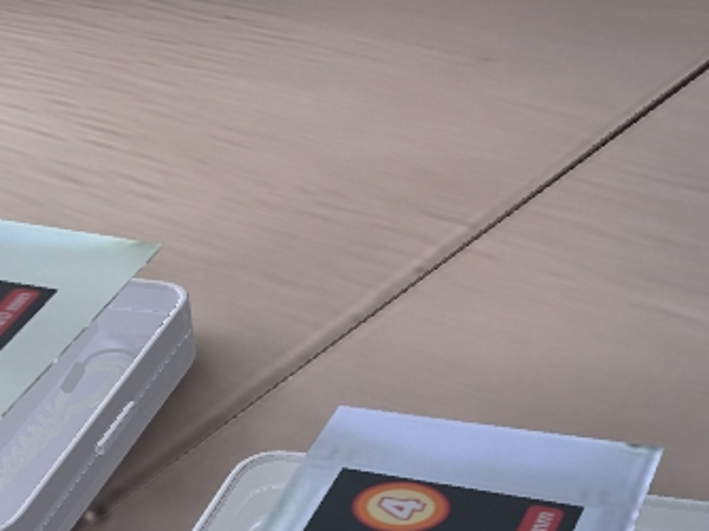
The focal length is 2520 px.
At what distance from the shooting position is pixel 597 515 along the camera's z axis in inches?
11.76

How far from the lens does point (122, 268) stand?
36.5 cm

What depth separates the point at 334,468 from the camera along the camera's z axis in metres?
0.309

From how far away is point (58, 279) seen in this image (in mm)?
362

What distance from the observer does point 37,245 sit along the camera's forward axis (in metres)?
0.372

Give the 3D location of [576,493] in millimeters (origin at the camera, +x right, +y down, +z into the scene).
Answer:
(26, 27, 303)

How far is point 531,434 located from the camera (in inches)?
12.46

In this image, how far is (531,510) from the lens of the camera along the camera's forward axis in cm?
29.9

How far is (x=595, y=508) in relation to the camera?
0.300 meters

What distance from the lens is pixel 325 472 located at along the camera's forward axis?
308mm

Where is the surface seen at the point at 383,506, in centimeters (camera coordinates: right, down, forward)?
(0.3, 2.8, 30.0)
